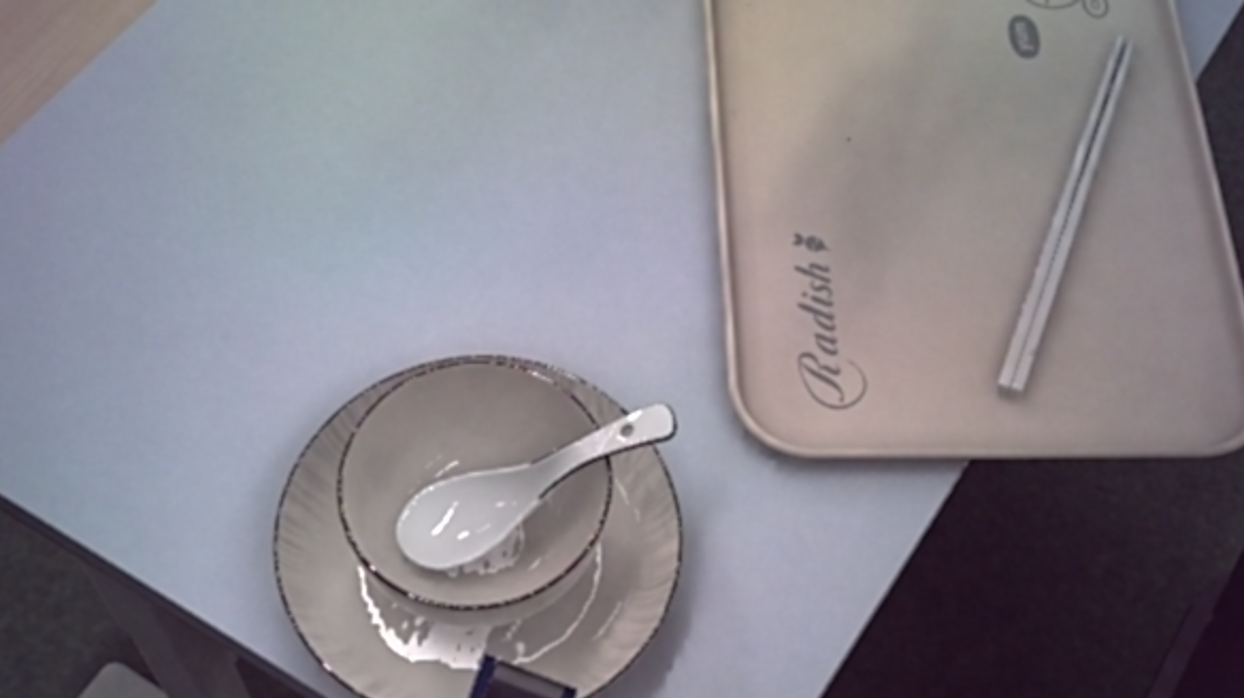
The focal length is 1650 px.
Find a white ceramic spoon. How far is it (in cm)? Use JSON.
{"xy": [467, 501], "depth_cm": 73.1}
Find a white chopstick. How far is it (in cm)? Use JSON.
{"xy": [1068, 239], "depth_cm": 84.2}
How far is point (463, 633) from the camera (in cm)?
73.0
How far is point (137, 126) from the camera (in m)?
0.857
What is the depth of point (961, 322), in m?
0.825
